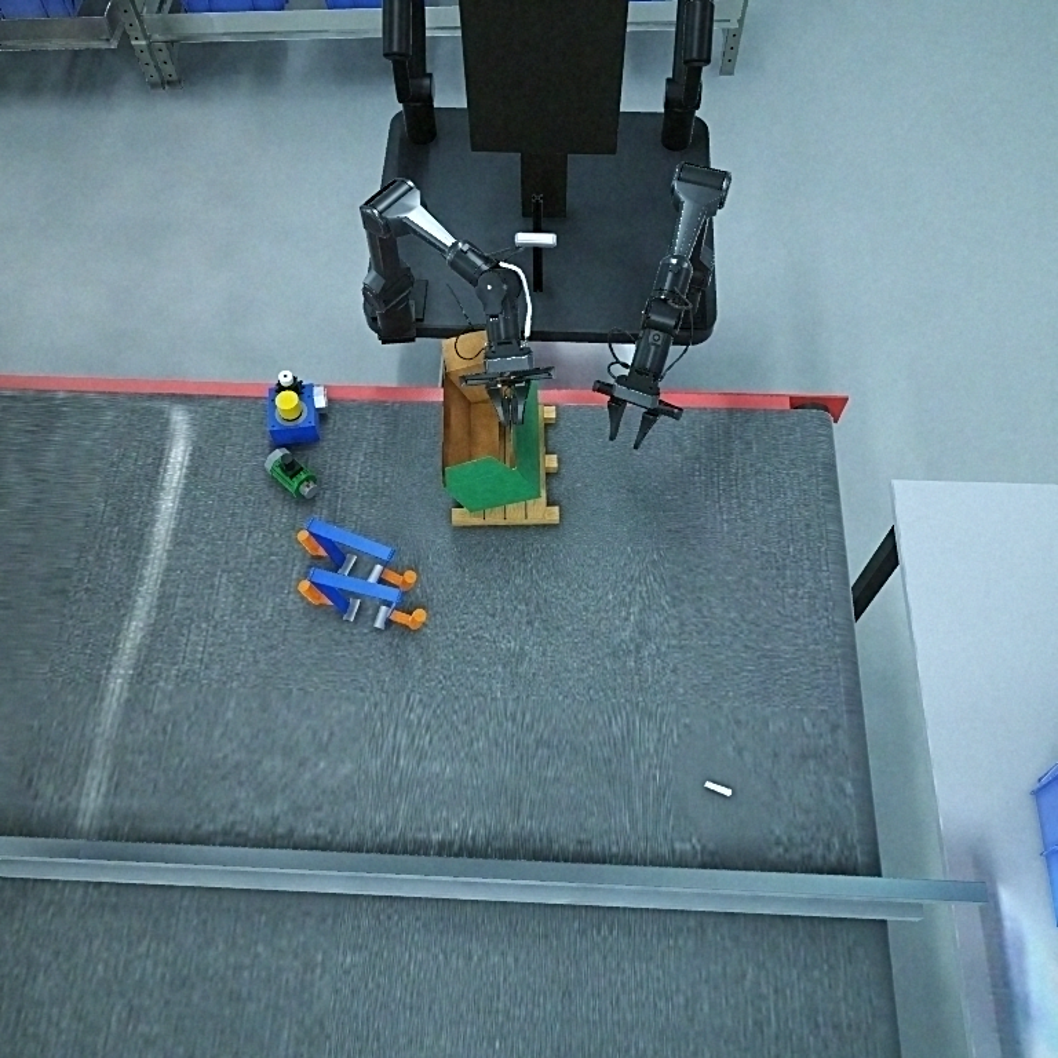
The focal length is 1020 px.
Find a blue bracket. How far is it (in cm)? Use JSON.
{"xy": [313, 540], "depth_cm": 185.5}
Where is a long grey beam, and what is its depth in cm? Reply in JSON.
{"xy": [863, 890], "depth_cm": 154.6}
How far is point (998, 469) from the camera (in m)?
2.865
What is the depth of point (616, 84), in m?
1.941
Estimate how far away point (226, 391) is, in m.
2.073
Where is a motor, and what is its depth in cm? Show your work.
Location: (288, 474)
Edges: (270, 454), (314, 494)
Size in the image = √((314 - 270)² + (494 - 454)²) = 59 px
Real size ≈ 11.3 cm
Depth = focal length × real size / size in the image = 1020 × 11.3 / 59 = 195.4 cm
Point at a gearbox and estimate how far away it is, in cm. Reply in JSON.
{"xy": [314, 396], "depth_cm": 199.6}
